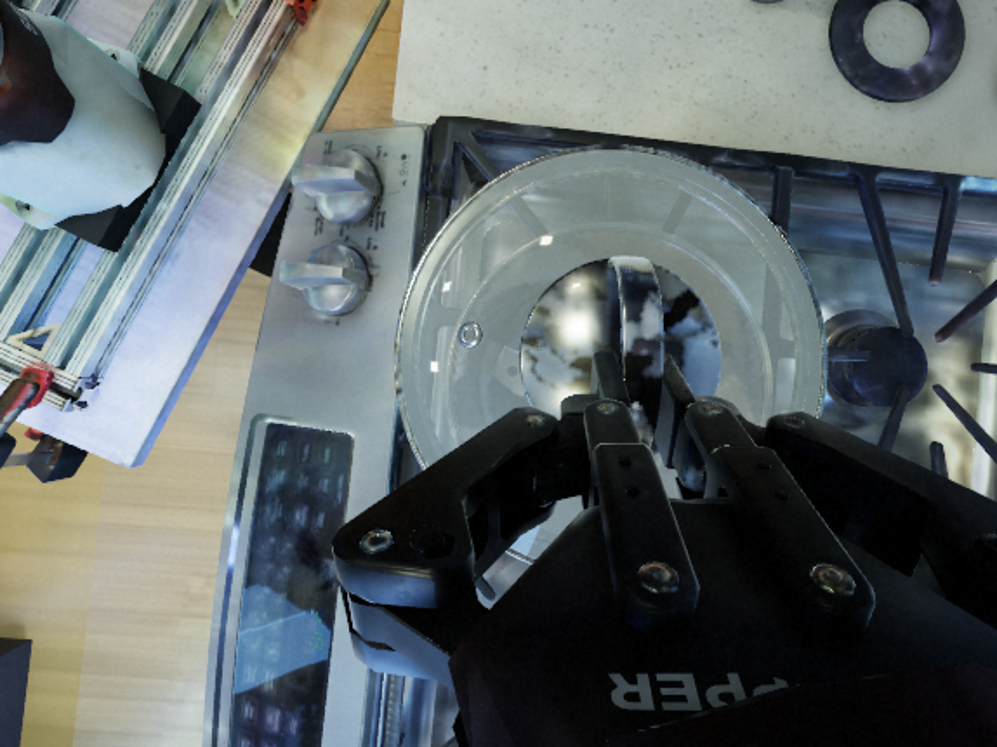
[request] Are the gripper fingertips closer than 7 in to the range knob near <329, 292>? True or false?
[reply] False
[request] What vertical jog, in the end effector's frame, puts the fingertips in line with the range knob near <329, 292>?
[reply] Down: 1.1 in
